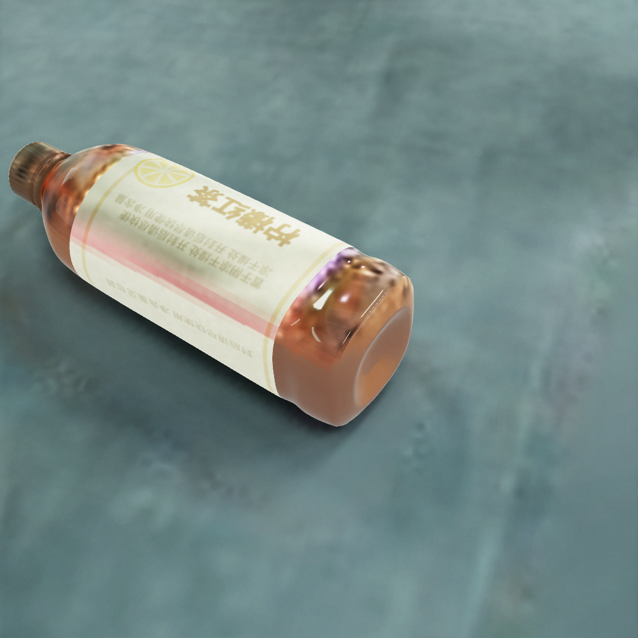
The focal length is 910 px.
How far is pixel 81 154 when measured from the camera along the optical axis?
390 mm

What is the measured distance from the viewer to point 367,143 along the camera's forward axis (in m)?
0.474

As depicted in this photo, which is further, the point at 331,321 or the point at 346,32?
the point at 346,32

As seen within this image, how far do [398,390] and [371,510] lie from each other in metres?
0.055

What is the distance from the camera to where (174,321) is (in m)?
0.368

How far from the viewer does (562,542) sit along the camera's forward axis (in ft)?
1.097

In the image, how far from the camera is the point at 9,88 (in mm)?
517

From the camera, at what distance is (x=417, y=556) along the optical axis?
1.094ft

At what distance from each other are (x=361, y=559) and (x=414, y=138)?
23.2cm

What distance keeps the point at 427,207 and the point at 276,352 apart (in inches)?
5.62

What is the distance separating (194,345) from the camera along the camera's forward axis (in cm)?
37.6

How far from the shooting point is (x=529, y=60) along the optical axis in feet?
1.678

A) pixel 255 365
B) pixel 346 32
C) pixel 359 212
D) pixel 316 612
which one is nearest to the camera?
pixel 316 612

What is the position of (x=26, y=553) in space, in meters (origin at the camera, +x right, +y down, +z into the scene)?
(-0.109, 0.087, 0.341)

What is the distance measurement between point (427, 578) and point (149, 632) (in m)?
0.100

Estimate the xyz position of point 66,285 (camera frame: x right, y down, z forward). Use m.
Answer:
(-0.117, -0.015, 0.423)

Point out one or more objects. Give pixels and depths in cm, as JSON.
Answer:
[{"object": "brown bottle", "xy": [274, 334], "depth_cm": 33.4}]

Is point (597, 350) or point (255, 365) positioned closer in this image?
point (255, 365)
